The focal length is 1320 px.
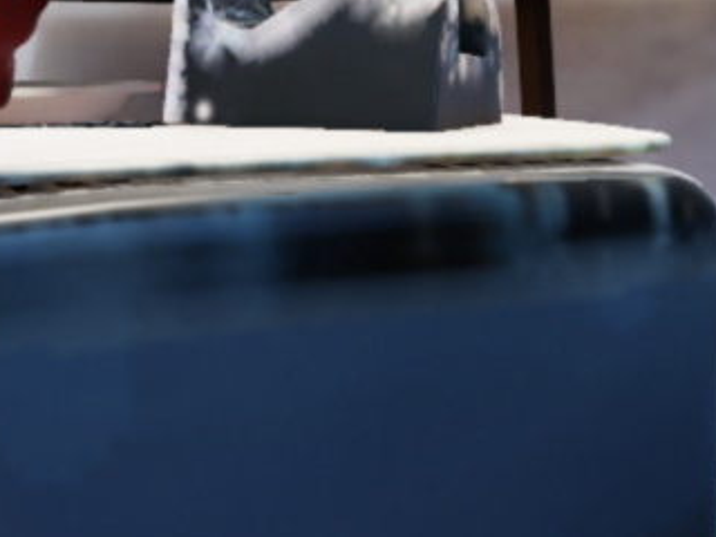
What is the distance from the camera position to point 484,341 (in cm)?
51.1

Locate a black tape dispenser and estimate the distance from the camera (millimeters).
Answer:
(229, 54), 663 millimeters

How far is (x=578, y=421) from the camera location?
1.750 ft

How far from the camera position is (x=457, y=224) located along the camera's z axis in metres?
0.499

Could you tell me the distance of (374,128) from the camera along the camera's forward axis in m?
0.620

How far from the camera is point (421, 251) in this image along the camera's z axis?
49.4 centimetres

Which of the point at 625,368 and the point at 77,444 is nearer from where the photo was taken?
the point at 77,444

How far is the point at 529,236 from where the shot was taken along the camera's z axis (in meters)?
0.511

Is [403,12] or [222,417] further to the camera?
[403,12]

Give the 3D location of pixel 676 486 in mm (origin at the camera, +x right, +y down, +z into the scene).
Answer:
(137, 94, 558)

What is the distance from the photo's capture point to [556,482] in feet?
1.752

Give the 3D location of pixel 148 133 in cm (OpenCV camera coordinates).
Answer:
(-9.6, -6.3, 62.8)

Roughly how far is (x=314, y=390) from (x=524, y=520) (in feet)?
0.363

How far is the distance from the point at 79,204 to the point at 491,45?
26.3 centimetres

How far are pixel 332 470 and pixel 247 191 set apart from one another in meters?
0.108

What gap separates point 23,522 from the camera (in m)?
0.452

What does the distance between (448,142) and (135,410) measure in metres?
0.175

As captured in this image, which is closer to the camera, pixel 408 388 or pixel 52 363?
pixel 52 363
